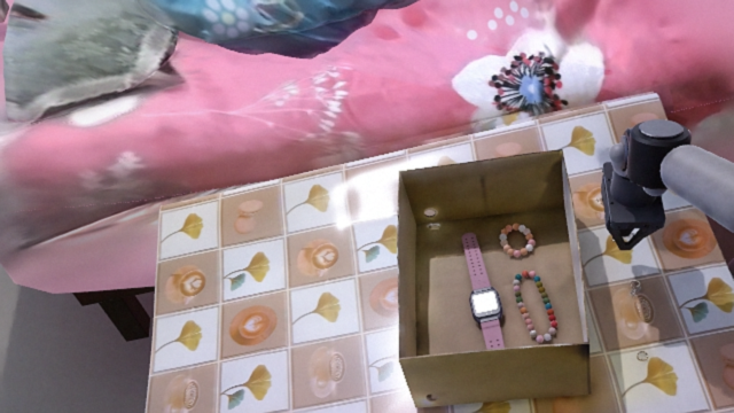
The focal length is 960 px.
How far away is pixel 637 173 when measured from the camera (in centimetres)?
103.7

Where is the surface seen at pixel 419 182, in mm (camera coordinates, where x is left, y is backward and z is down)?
(-73, -1350, -33)

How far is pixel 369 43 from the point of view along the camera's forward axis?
165.1cm

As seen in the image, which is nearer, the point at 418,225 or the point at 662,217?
the point at 662,217

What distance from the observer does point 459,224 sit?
55.25 inches

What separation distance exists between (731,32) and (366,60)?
0.585 meters

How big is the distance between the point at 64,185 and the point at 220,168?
276 millimetres

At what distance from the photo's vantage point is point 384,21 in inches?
66.24

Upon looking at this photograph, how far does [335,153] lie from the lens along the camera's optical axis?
155.0 centimetres

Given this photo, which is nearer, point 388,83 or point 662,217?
point 662,217

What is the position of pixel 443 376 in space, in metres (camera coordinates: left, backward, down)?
(-0.093, -1.164, 0.207)

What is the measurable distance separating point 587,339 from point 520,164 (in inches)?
11.99

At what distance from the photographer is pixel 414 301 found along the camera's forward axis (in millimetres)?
1323

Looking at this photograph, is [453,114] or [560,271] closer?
[560,271]

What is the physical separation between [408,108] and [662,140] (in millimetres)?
592

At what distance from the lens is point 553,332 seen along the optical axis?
1.242 m

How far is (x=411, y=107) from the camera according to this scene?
1.544 meters
